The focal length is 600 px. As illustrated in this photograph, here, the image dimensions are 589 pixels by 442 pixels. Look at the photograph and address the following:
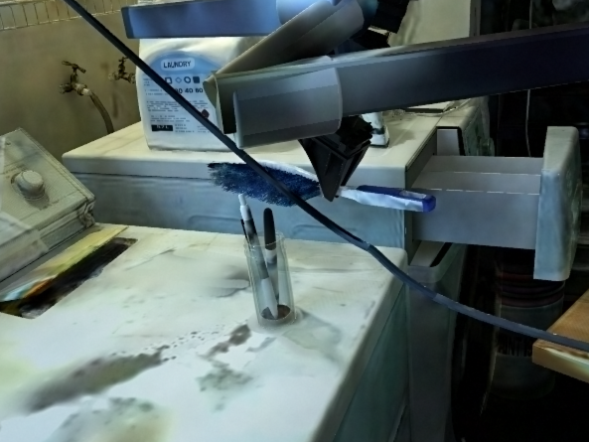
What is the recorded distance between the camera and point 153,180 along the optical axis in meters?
1.04

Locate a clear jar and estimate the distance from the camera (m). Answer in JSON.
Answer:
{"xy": [273, 267], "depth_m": 0.624}

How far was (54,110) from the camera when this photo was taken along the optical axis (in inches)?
56.66

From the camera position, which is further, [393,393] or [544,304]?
[544,304]

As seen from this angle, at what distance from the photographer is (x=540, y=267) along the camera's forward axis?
837 millimetres

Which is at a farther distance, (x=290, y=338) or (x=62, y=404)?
(x=290, y=338)

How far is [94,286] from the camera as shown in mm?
787

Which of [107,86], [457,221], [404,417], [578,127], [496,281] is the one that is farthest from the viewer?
[578,127]

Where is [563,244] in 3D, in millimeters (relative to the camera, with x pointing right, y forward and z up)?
(359, 815, -32)

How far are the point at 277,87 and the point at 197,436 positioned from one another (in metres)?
0.37

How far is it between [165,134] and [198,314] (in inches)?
18.03

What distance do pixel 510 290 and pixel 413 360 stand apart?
2.575 feet

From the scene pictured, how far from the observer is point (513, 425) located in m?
1.79

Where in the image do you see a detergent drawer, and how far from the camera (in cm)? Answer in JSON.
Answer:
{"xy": [512, 218], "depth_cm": 85.4}

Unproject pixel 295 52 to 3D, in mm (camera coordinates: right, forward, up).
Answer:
(0, 255, 72)

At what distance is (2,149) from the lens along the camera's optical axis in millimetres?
909

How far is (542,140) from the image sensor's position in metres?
2.20

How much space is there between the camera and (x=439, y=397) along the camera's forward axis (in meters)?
0.99

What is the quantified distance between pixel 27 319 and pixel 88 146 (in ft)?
1.67
